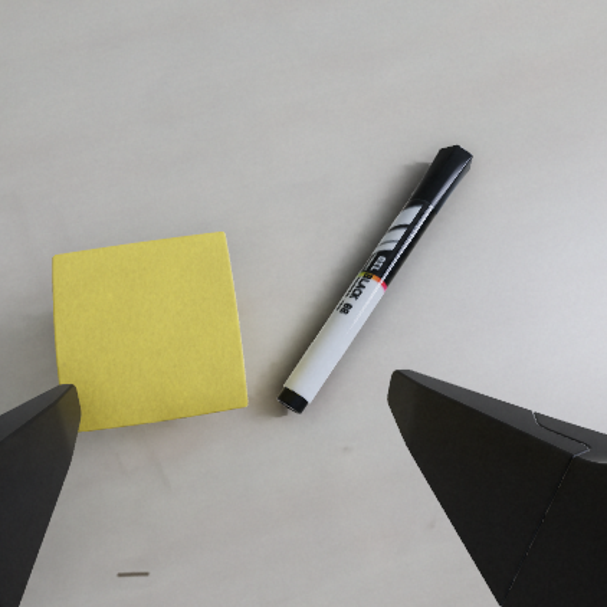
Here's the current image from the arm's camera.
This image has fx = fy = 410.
Work out how far the point at (321, 361) is from the camera's viewpoint. Give it in centimetres.
18.4 cm

Find out if the yellow cube seen at (150, 341) is farther than 30 cm from the camera
True or false?
False

Which would the camera see as farther away: the point at (335, 386) or the point at (496, 590)?
The point at (335, 386)

Estimate the extra distance from the camera to the point at (414, 55) compared with the point at (240, 568). Give it in centimetres.
8.4 cm

